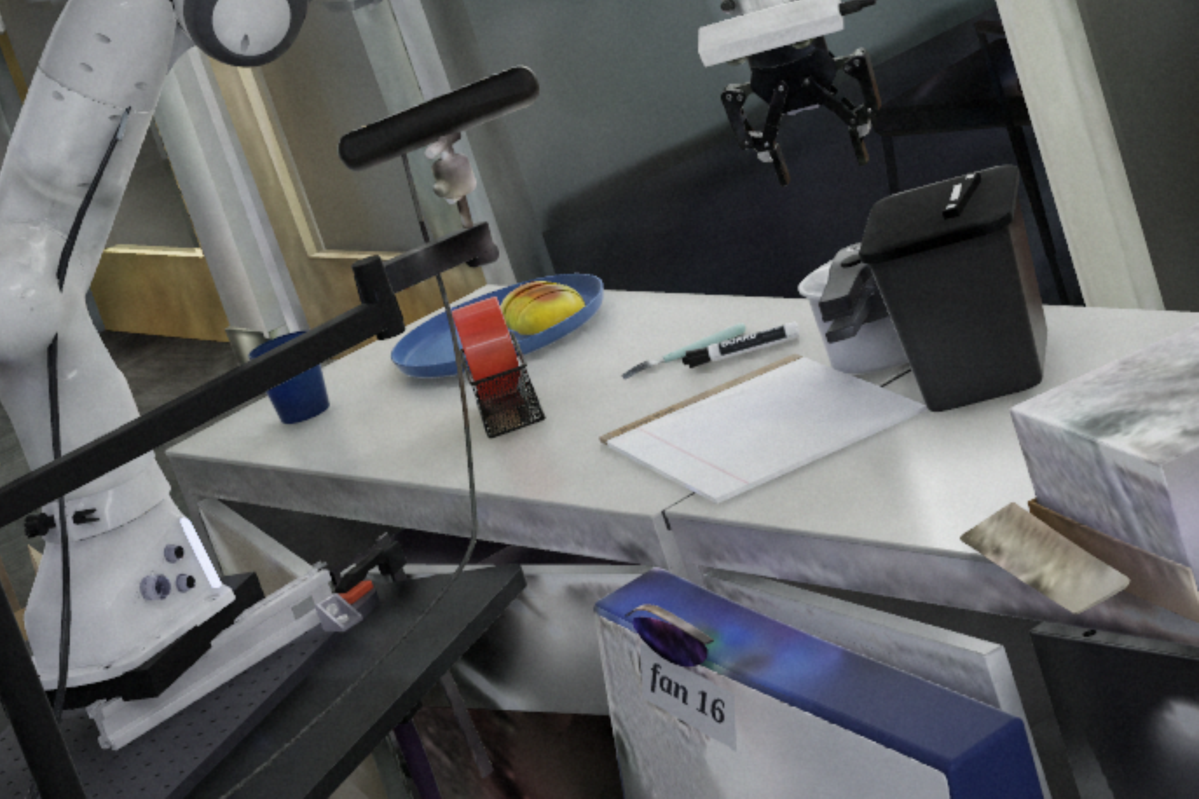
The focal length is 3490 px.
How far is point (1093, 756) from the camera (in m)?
2.744
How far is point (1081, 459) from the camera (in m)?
2.574
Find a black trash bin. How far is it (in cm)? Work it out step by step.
Position in the image: (990, 279)
Edges: (949, 244), (1009, 394)
Apparent size = sqrt((1009 - 949)^2 + (394 - 244)^2) = 162 px
Actual size ≈ 14.8 cm
Depth = focal length * actual size / apparent size = 3490 * 14.8 / 162 = 318.8 cm
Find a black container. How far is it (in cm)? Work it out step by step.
Position in the image: (927, 224)
Edges: (863, 235), (1017, 193)
Apparent size = sqrt((1017 - 863)^2 + (235 - 193)^2) = 160 px
Actual size ≈ 14.1 cm
Depth = focal length * actual size / apparent size = 3490 * 14.1 / 160 = 307.6 cm
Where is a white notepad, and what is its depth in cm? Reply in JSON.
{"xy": [763, 410], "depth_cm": 326.6}
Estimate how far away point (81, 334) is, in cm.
309.2
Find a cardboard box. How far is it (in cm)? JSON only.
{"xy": [1082, 569], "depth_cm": 254.8}
